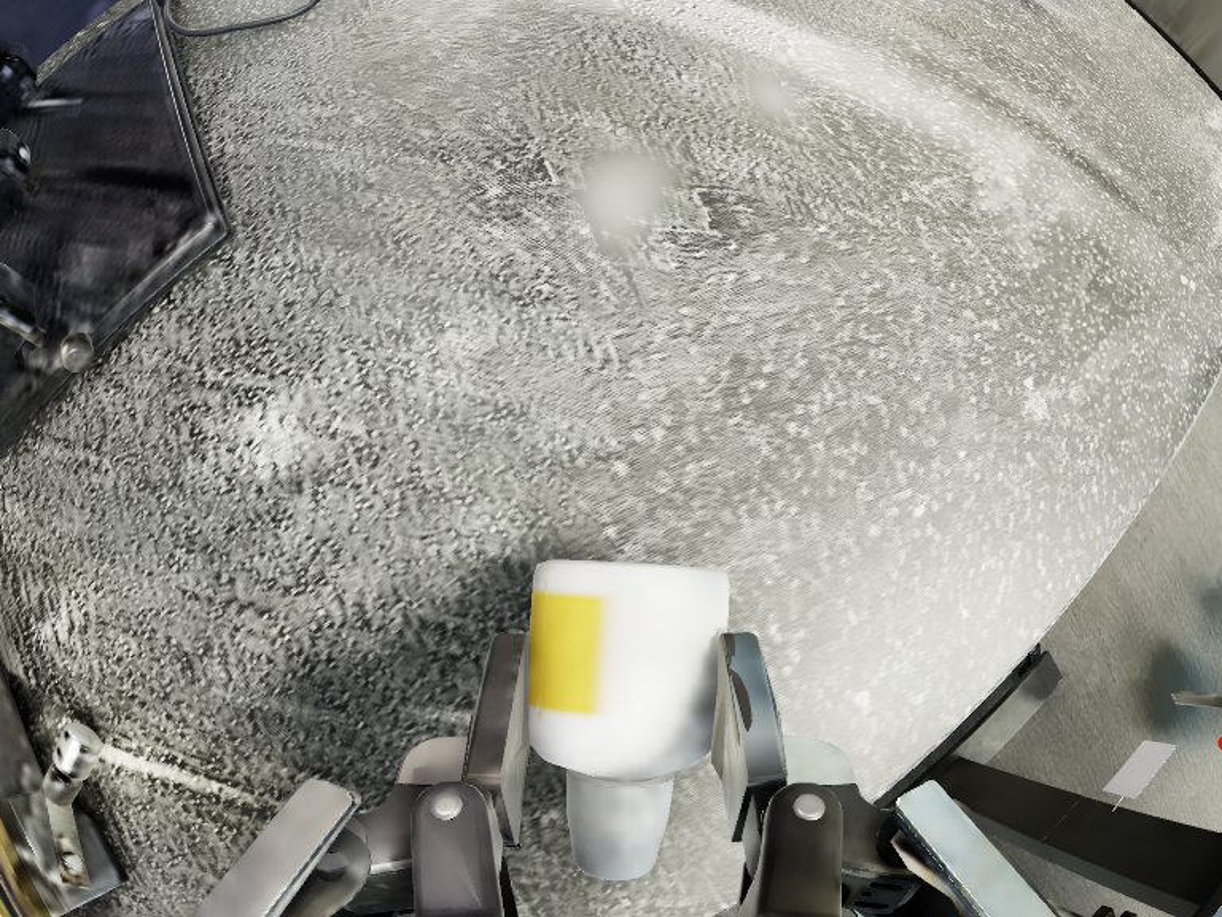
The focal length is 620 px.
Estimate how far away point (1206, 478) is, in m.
1.056
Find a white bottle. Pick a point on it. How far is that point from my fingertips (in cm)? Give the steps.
Where the fingertips would meet: pixel (623, 666), depth ≈ 12.6 cm
White bottle: pixel (646, 685), depth ≈ 11.3 cm
Ahead = object depth - fingertip depth = 11.3 - 12.6 = -1.3 cm
Right of the fingertips ≈ 0.4 cm
Down from the fingertips ≈ -0.1 cm
Straight-line distance = √(ahead² + right² + down²) = √((-1.3)² + 0.4² + (-0.1)²) = 1.4 cm
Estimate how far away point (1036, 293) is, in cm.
19.4
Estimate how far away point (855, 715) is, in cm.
16.0
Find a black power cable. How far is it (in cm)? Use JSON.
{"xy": [225, 29], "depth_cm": 22.4}
